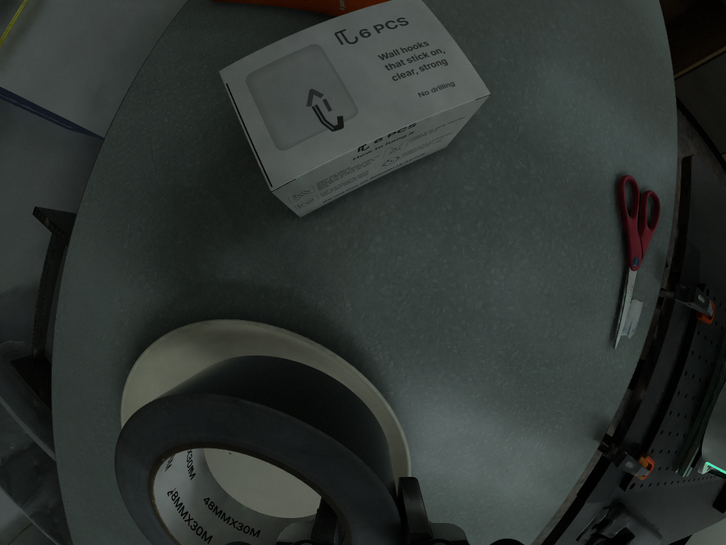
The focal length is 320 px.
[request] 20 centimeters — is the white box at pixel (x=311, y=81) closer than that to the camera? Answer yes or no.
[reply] Yes.
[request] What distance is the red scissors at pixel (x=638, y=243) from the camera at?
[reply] 23.7 centimeters.
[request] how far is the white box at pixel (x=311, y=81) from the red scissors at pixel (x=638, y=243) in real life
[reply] 32.2 centimeters.
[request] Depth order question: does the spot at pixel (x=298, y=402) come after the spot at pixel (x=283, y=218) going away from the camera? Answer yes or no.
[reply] No.
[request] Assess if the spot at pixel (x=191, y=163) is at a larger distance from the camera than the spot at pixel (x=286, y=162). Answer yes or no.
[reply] Yes.
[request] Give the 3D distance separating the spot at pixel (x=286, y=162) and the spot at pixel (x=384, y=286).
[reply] 12.6 centimeters.
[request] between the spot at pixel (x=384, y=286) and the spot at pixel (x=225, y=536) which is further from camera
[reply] The spot at pixel (x=384, y=286).
